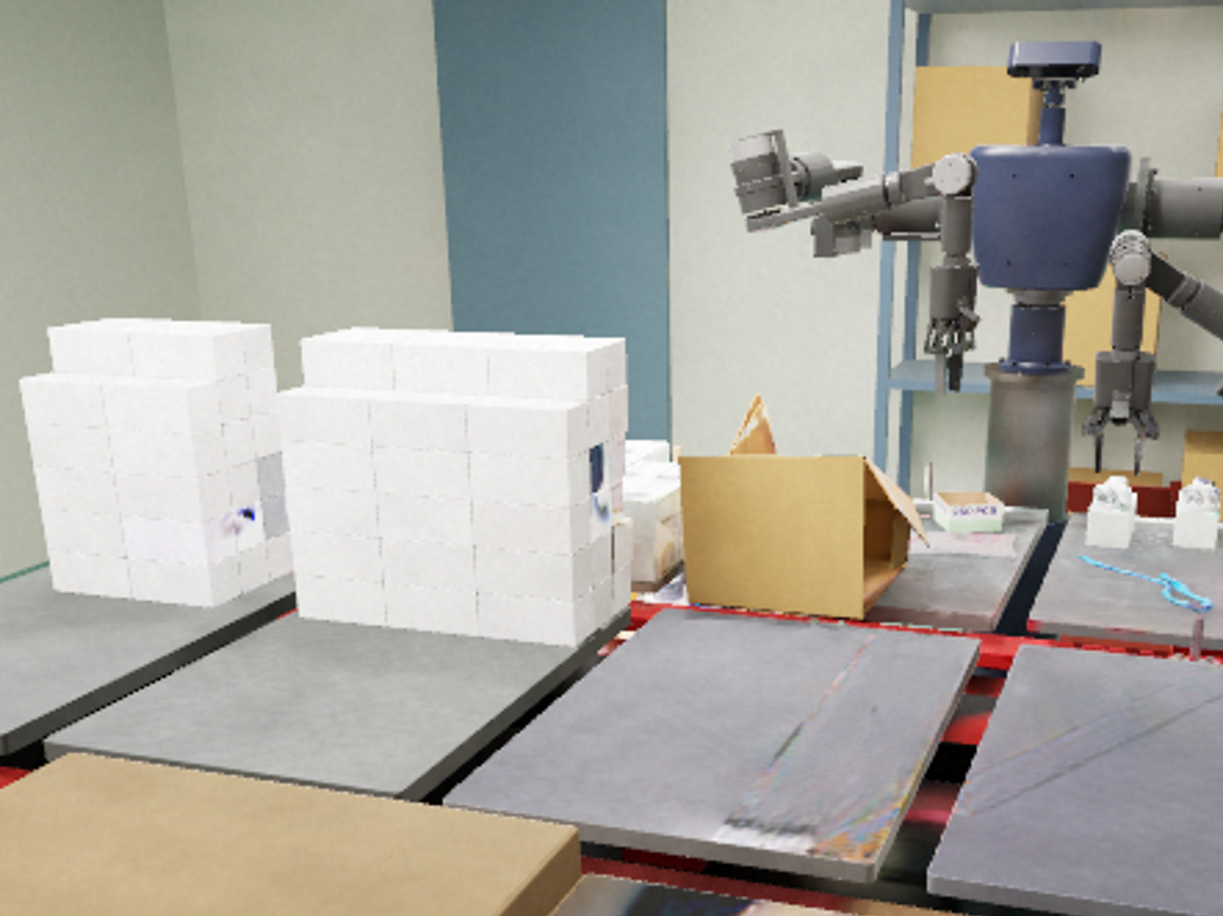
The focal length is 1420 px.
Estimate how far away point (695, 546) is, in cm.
200.5
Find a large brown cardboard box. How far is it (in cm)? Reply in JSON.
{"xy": [731, 532], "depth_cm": 198.1}
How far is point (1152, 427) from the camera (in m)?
2.278
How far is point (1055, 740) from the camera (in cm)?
156.7
